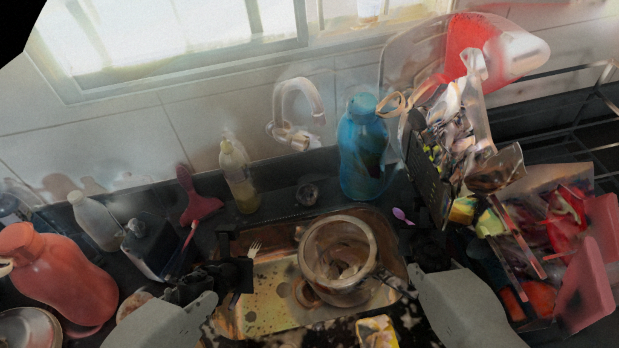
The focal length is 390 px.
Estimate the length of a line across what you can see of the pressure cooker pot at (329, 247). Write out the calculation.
Physical span ≈ 19.7 cm
Opposite edges: (317, 294), (379, 248)
Span in the image = sqrt((379 - 317)^2 + (294 - 248)^2) = 77 px
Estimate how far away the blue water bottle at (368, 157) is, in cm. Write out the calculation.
Physical span ≈ 11.0 cm
Opposite edges: (340, 154), (385, 160)
Span in the image = sqrt((385 - 340)^2 + (160 - 154)^2) = 45 px
Distance from the camera = focal length * physical span / span in the image = 390 * 11.0 / 45 = 95.3 cm
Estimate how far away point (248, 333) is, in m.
1.012
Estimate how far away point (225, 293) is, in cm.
72.0
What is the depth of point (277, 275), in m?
1.113
